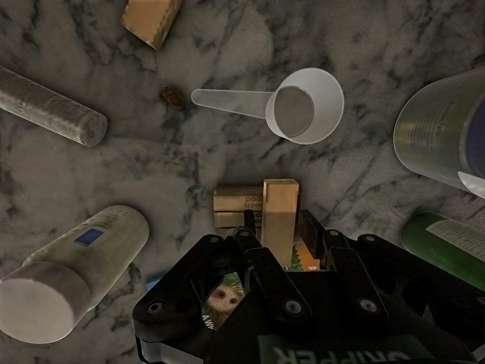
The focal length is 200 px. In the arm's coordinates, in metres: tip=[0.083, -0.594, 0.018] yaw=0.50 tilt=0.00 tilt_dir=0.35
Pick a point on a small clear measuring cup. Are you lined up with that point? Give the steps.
Small clear measuring cup: pixel (310, 110)
Spot straight below the gripper: (273, 216)
Gap right in the picture: about 0.031 m
Gap up in the picture: about 0.089 m
Picture right, in the arm's axes = (cos(yaw), sin(yaw)) = (cos(0.50), sin(0.50)) = (0.878, 0.479)
Picture up, in the arm's axes = (-sin(yaw), cos(yaw)) = (-0.479, 0.878)
Move = gap right * picture right + gap up * picture up = 0.031 * (0.878, 0.479) + 0.089 * (-0.479, 0.878) = (-0.015, 0.093) m
Goal = tip + move = (0.083, -0.594) + (-0.015, 0.093) = (0.068, -0.501) m
Distance to move = sqrt((-0.015)^2 + 0.093^2) = 0.094 m
Lined up (within 0.02 m)? 0.094 >= 0.02, so no
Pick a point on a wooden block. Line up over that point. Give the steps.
Wooden block: pixel (227, 196)
Spot straight below the gripper: (273, 216)
Gap right in the picture: about -0.041 m
Gap up in the picture: about 0.018 m
Picture right, in the arm's axes = (cos(yaw), sin(yaw)) = (cos(0.50), sin(0.50)) = (0.878, 0.479)
Picture up, in the arm's axes = (-sin(yaw), cos(yaw)) = (-0.479, 0.878)
Move = gap right * picture right + gap up * picture up = -0.041 * (0.878, 0.479) + 0.018 * (-0.479, 0.878) = (-0.045, -0.004) m
Goal = tip + move = (0.083, -0.594) + (-0.045, -0.004) = (0.038, -0.598) m
Distance to move = sqrt((-0.045)^2 + (-0.004)^2) = 0.045 m
Lined up to begin with (within 0.02 m)? 0.045 >= 0.02, so no
